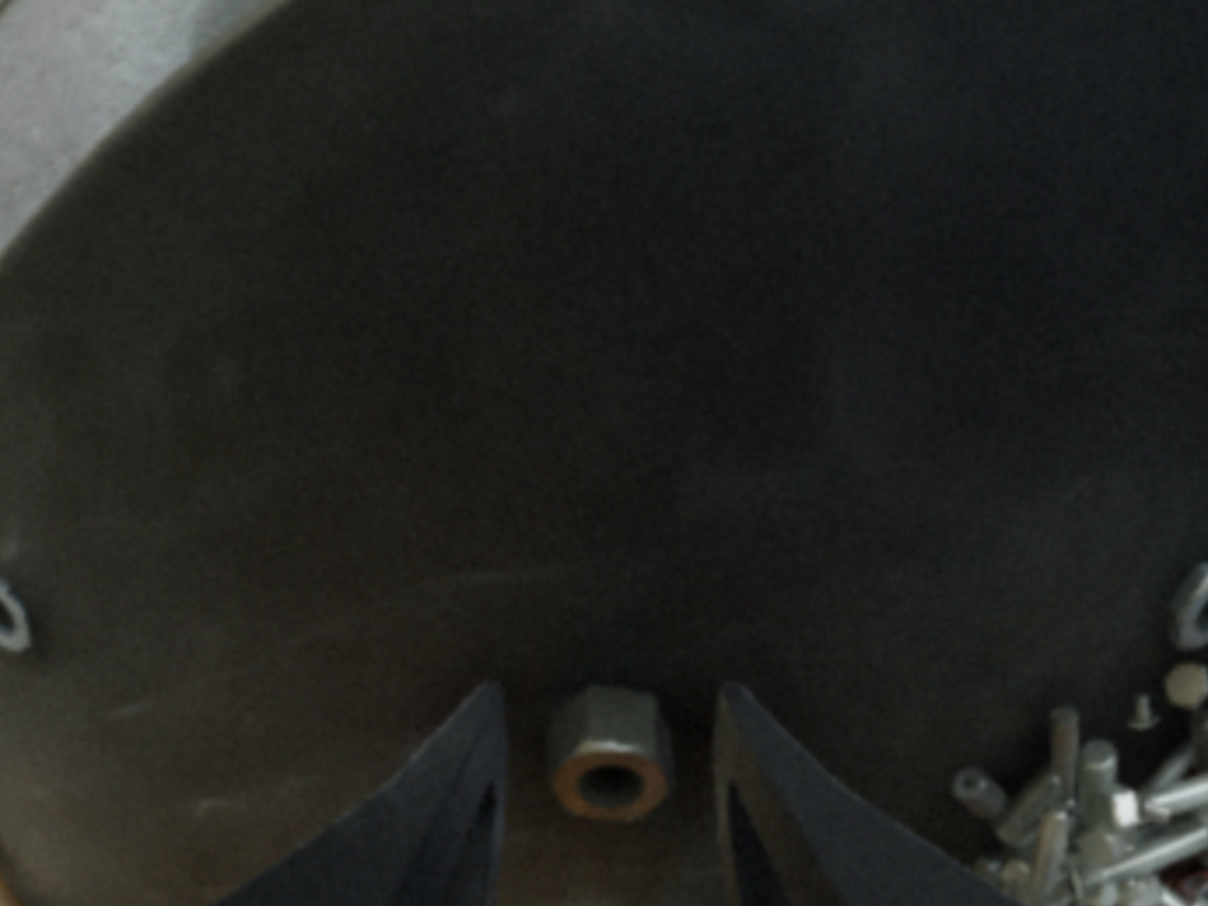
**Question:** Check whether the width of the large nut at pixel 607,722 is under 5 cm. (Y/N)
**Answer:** Y.

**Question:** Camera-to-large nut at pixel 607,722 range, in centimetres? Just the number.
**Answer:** 10.0

